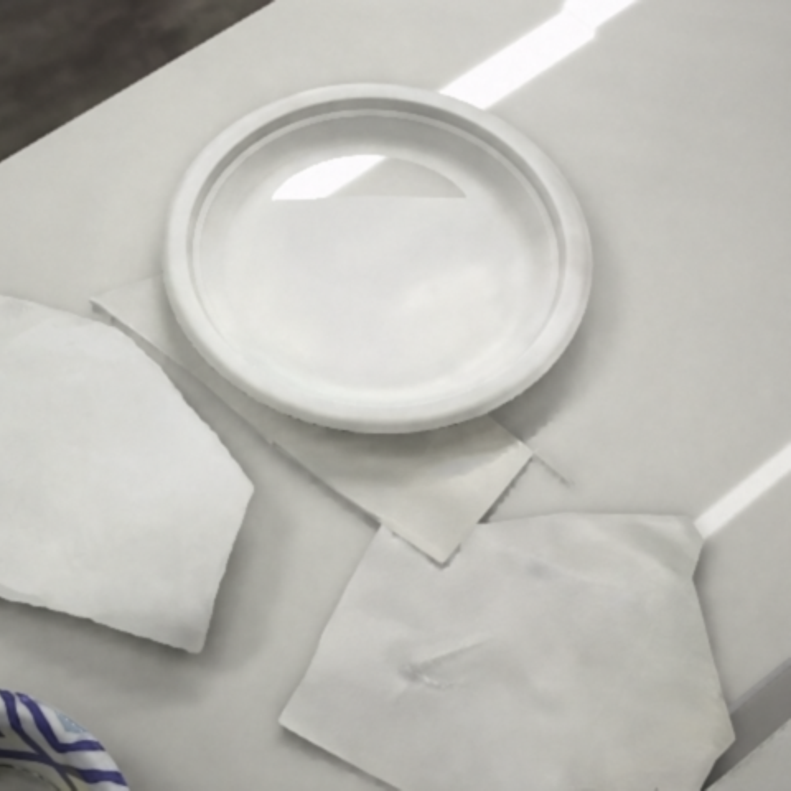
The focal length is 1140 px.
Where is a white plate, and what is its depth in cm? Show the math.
Location: (381, 299)
Edges: (161, 259), (591, 259)
Span in the image = 591 − 161 = 430 px
Physical span ≈ 22.4 cm
Distance = focal length × physical span / span in the image = 1140 × 22.4 / 430 = 59.4 cm
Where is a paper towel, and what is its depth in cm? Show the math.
Location: (551, 655)
Edges: (315, 651), (711, 651)
Span in the image = 711 − 315 = 396 px
Physical span ≈ 17.8 cm
Distance = focal length × physical span / span in the image = 1140 × 17.8 / 396 = 51.2 cm
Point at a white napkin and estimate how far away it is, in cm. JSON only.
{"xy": [83, 526], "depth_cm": 53.8}
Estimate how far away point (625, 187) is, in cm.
64.1
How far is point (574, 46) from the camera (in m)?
0.690
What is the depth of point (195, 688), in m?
0.518
